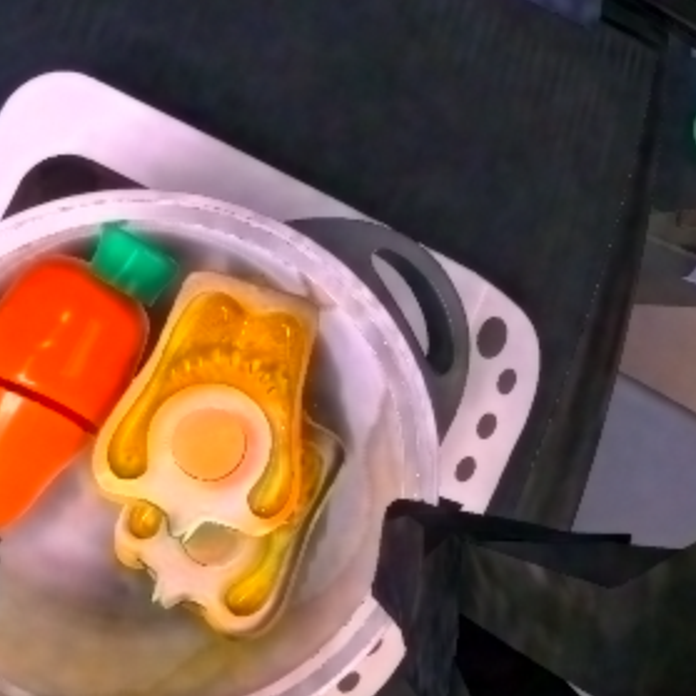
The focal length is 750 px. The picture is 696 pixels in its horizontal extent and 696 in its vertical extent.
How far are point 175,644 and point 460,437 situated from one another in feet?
0.328

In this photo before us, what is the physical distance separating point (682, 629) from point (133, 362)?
134mm

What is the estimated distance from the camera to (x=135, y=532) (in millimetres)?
178

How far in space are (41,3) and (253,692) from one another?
20.4 cm

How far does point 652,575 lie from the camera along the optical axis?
0.164 ft

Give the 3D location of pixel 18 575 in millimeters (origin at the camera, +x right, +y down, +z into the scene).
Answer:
(-83, 63, 178)

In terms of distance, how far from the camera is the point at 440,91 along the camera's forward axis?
0.242 meters

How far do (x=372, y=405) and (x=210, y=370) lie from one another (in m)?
0.037

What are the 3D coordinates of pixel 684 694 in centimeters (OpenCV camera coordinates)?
(2.4, 2.5, 4.5)

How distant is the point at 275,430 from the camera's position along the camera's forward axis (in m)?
0.164

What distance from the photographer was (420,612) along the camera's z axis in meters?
0.086

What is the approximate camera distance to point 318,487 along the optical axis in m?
0.182

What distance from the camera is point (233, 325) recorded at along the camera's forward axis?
0.163 meters

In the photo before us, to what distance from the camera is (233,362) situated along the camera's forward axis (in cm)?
16.0

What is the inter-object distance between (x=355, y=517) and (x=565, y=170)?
152 mm

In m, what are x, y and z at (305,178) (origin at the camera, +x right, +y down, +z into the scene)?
(-0.013, -0.053, 0.231)

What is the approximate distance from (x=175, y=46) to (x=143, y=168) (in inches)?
2.25

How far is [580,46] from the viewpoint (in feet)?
0.845
